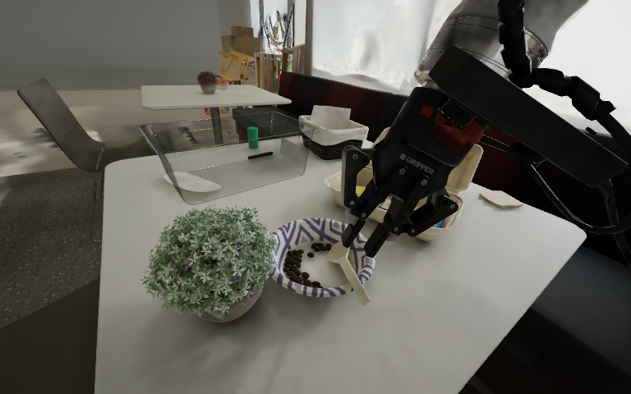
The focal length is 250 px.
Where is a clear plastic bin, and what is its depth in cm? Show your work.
Location: (238, 148)
Edges: (162, 165), (308, 151)
Size in the image = sqrt((308 - 162)^2 + (165 - 151)^2) = 147 px
Real size: about 29.4 cm
Depth = focal length * real size / size in the image = 250 * 29.4 / 147 = 50.0 cm
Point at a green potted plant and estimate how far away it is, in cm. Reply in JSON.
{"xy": [220, 275], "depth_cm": 22.5}
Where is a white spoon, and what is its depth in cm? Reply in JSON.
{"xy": [341, 257], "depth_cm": 36.5}
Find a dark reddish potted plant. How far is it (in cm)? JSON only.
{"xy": [204, 77], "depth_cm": 148.2}
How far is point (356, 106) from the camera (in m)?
1.68
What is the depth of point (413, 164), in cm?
24.4
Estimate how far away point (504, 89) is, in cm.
13.8
